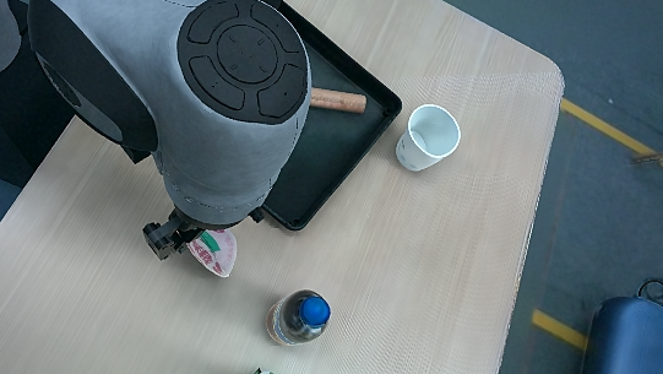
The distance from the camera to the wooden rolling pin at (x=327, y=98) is 76.7 centimetres.
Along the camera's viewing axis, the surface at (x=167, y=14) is 25.7 centimetres out.
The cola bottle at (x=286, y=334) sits 57.5 centimetres from the camera.
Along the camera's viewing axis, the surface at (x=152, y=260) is 64.8 centimetres out.
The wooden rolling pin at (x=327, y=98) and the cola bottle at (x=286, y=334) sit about 36.2 centimetres from each other.
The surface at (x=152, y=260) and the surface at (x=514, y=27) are 179.6 centimetres apart.
